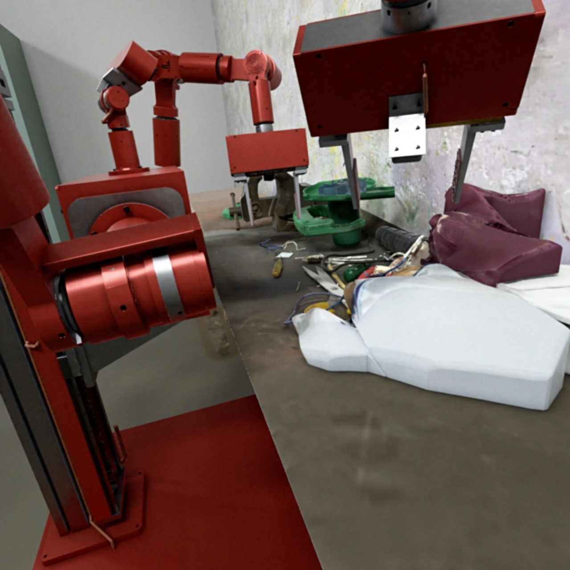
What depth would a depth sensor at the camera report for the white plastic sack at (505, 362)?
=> ~36.5 cm
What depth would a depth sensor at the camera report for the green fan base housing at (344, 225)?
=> ~87.0 cm
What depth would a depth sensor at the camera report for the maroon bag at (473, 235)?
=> ~50.3 cm
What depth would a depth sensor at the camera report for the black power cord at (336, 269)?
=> ~75.0 cm
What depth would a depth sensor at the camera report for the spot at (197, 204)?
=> ~176.5 cm
